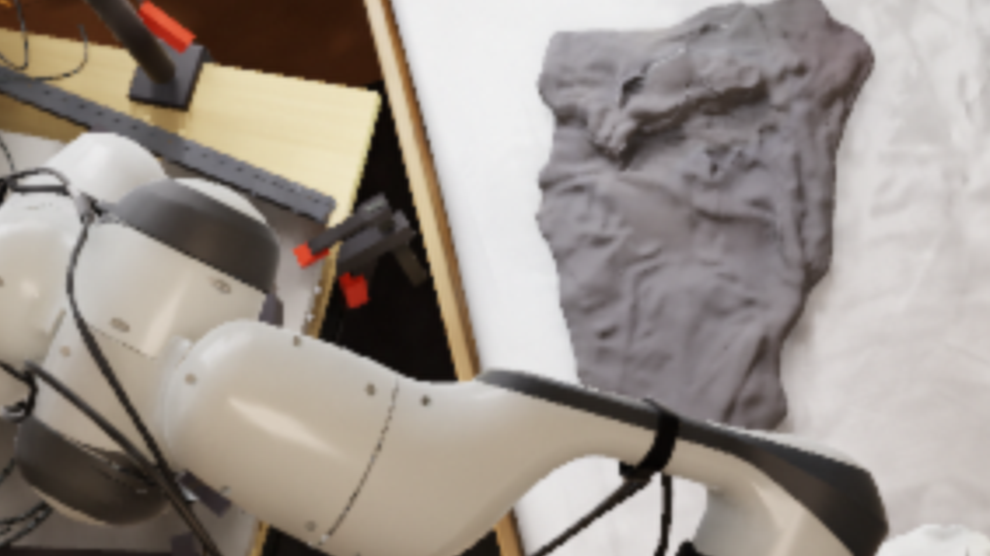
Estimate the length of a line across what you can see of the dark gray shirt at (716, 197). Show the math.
Real size ≈ 28.8 cm
Edges: (545, 161), (832, 222)
Size in the image = √((832 - 545)² + (222 - 161)²) = 293 px
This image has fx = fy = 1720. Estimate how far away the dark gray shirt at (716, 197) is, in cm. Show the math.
Distance = focal length · real size / size in the image = 1720 · 28.8 / 293 = 169.1 cm
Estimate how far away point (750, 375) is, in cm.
165.4
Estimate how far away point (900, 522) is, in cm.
159.9
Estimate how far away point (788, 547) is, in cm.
98.1
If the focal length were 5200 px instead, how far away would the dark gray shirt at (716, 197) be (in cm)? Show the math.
Distance = focal length · real size / size in the image = 5200 · 28.8 / 293 = 511.1 cm
